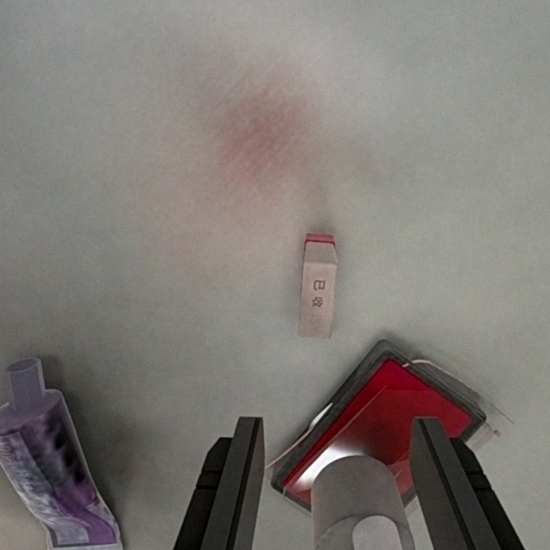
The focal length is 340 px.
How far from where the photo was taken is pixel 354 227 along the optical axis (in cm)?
19.8

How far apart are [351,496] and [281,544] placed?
10.9cm

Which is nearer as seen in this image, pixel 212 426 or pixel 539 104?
pixel 539 104

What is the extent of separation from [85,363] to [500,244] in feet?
0.89

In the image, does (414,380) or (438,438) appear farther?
(414,380)

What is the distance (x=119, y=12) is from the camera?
7.09 inches

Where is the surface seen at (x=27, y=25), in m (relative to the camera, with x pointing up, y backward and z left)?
(0.138, -0.189, 0.134)

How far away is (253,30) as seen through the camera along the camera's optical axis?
17.3cm

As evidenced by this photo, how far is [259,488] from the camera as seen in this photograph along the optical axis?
109 mm

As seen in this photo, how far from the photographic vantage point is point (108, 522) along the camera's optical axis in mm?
274

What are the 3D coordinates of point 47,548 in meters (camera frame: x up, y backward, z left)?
(-0.188, -0.288, 0.155)

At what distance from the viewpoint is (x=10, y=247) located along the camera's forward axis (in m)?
0.23

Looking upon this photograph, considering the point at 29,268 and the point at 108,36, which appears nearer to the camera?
the point at 108,36

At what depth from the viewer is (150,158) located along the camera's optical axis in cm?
20.1

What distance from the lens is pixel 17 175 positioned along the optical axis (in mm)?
214

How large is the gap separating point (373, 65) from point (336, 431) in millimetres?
220

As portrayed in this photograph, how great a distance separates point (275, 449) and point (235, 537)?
180 mm
